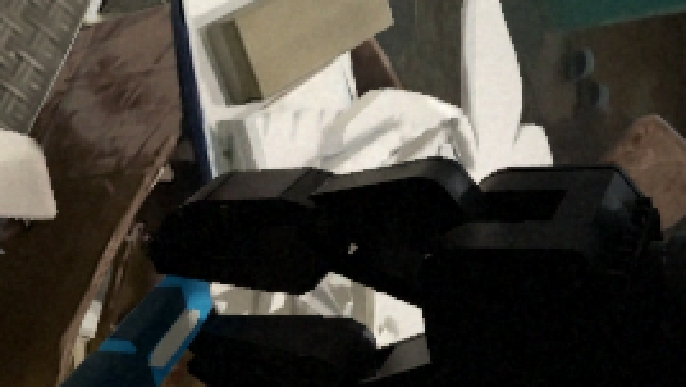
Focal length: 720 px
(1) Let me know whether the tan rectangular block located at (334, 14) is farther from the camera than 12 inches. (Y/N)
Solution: Y.
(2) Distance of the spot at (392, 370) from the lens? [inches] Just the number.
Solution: 10.1
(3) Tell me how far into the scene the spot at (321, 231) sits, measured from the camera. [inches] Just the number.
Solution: 9.4
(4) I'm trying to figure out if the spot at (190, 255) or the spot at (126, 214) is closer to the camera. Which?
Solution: spot at (190, 255)
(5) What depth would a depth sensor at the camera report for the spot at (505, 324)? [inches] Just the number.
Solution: 8.2
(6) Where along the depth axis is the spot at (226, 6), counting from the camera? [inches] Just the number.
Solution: 18.1
